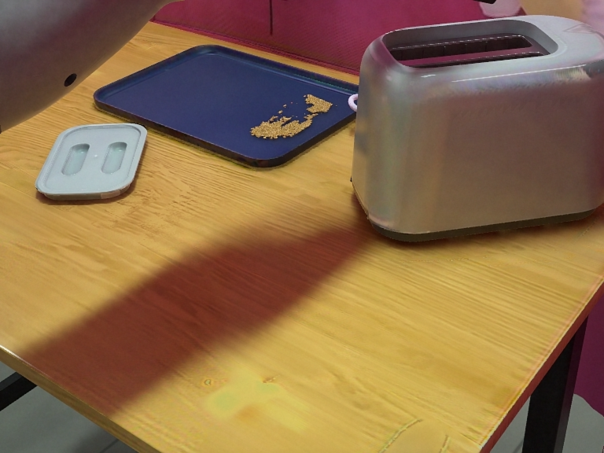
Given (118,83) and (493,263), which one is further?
(118,83)

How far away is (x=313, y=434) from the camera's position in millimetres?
595

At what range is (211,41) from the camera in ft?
4.044

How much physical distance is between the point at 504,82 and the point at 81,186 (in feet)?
1.433

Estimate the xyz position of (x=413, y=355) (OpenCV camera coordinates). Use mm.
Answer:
(86, 100, 660)

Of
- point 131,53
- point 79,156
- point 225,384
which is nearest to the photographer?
point 225,384

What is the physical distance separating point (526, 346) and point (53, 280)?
410 millimetres

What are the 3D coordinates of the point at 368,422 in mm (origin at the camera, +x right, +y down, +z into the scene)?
(47, 139, 603)

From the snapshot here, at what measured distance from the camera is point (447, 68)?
0.709m

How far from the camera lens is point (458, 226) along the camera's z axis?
771 millimetres

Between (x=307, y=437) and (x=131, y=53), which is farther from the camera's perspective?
(x=131, y=53)

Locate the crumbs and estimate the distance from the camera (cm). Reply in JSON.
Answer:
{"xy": [266, 130], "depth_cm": 97.4}

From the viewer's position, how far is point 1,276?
0.766m

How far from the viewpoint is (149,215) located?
843mm

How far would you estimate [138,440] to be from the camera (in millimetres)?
601

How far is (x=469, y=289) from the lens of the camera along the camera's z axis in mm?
726

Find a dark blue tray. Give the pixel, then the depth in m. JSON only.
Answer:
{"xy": [197, 105], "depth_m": 1.045}

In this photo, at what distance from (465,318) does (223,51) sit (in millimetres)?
626

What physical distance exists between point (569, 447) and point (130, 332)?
1.090 metres

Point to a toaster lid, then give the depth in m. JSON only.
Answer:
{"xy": [97, 151], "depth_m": 0.939}
